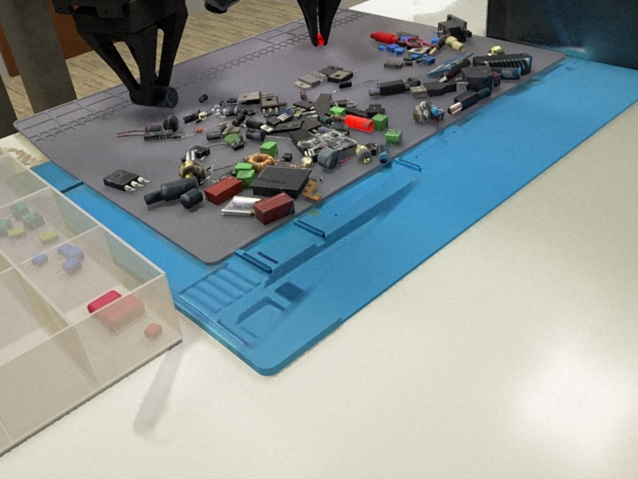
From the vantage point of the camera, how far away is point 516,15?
2.040 feet

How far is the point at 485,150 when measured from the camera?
1.541 ft

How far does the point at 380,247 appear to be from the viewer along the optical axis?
38.3cm

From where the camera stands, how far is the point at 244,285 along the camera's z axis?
1.197ft

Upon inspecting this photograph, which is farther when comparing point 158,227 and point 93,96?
point 93,96

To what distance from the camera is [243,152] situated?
19.37 inches

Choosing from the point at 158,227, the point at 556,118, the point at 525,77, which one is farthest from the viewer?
the point at 525,77

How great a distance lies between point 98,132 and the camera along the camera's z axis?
54.2cm

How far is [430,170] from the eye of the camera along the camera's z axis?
45.3 cm

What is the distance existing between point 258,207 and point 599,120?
281 millimetres

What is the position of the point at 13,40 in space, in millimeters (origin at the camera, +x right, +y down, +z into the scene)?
(-446, -290, 936)

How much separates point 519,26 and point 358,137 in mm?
248

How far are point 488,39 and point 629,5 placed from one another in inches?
5.62

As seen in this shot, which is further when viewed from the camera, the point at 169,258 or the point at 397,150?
the point at 397,150

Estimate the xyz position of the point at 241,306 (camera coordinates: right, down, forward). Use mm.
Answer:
(-42, 36, 350)

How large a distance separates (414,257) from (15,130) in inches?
30.30

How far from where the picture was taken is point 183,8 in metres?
0.527
